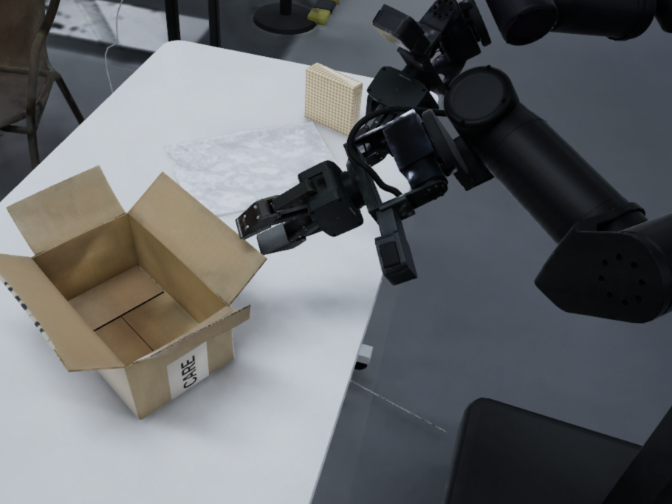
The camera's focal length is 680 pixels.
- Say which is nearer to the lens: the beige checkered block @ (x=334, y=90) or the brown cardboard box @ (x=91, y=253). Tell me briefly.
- Closer: the brown cardboard box
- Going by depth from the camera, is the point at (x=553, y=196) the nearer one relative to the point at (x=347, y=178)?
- Yep.
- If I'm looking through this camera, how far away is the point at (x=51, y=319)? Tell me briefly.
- About 712 millimeters.
